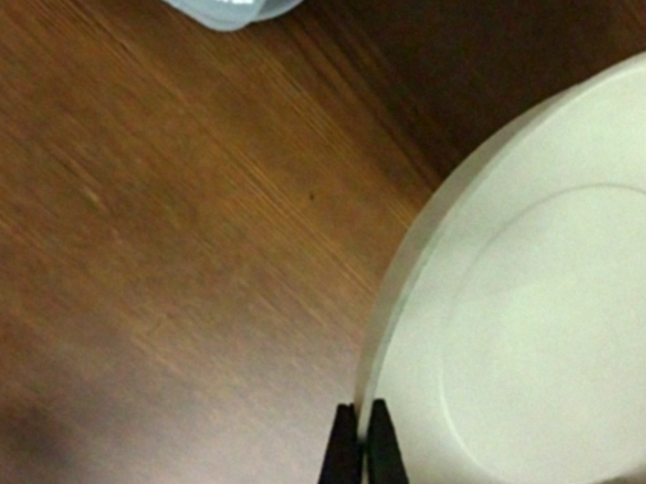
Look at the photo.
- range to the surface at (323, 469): 95 millimeters
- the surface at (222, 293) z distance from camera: 267 millimeters
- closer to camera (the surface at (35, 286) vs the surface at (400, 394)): the surface at (400, 394)
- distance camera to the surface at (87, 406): 267 millimeters
